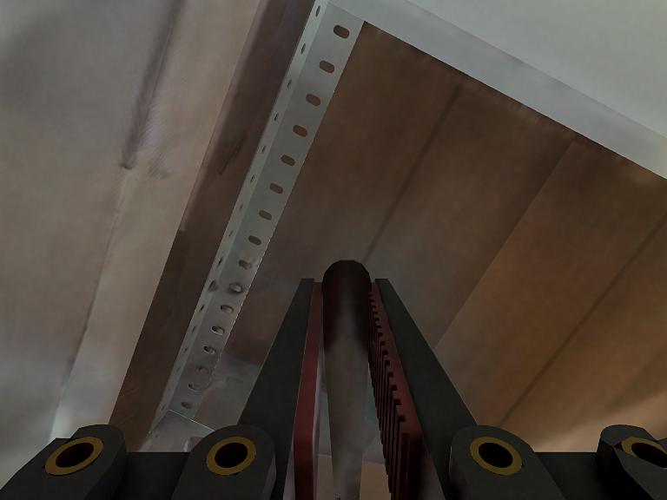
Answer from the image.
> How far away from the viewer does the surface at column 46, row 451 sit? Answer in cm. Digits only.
4.7
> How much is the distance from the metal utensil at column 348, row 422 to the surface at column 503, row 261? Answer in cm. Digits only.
25.6
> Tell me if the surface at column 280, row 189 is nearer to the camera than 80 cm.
yes
